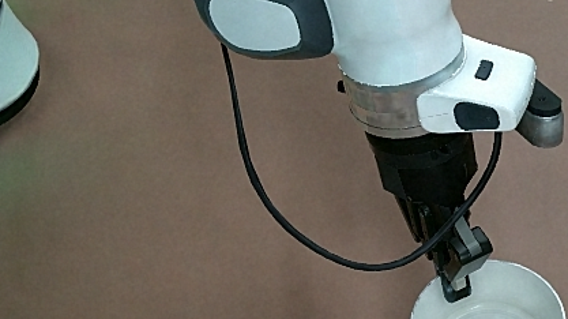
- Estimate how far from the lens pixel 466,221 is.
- 3 ft
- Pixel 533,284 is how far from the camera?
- 4 ft
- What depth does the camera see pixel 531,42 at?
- 5 ft
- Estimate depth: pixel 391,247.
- 4 ft
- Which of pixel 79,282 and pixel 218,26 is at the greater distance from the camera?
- pixel 79,282
